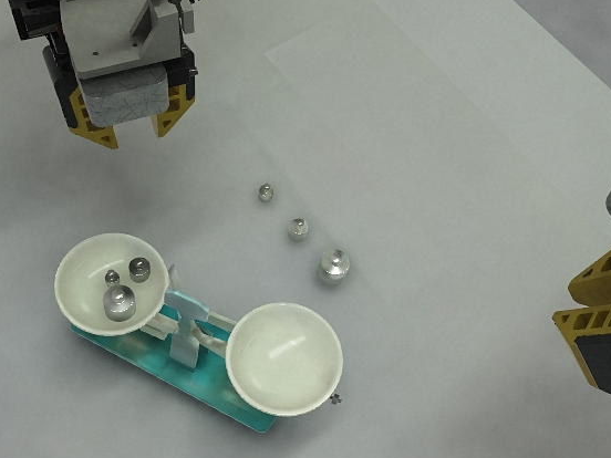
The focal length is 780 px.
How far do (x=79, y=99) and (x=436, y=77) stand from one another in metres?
0.367

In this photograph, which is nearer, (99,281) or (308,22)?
(99,281)

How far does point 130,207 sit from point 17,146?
0.345ft

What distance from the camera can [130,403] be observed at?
539 millimetres

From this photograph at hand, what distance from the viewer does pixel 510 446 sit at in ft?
1.855

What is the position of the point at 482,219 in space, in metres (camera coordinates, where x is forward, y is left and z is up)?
(0.652, -0.148, 0.008)

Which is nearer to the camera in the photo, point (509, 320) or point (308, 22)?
point (509, 320)

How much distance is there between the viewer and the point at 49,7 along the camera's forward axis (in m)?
0.436

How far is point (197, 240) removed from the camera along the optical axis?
0.605 m

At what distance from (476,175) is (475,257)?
80mm

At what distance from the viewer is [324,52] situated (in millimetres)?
711

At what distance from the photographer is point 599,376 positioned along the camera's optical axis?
39.0cm

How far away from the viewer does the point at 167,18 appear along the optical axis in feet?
1.206

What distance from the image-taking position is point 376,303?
0.602 m

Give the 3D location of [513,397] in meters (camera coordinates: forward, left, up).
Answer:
(0.583, -0.156, -0.127)

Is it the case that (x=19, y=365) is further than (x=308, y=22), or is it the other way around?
(x=308, y=22)

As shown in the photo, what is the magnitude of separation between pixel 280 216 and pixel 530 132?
0.815ft
